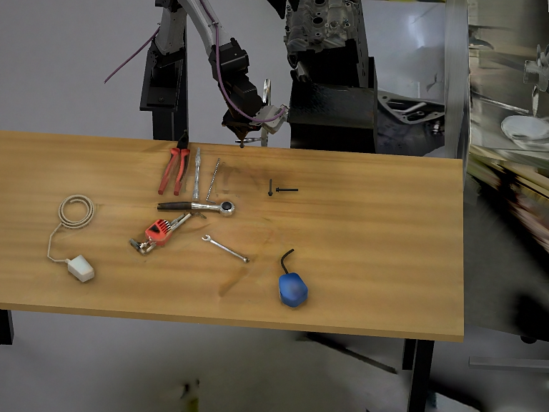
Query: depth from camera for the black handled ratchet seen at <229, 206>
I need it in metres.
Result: ~4.31 meters
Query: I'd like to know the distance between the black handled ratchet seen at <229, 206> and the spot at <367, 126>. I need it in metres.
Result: ~0.43 meters
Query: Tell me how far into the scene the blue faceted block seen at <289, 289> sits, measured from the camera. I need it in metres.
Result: ~4.12 meters
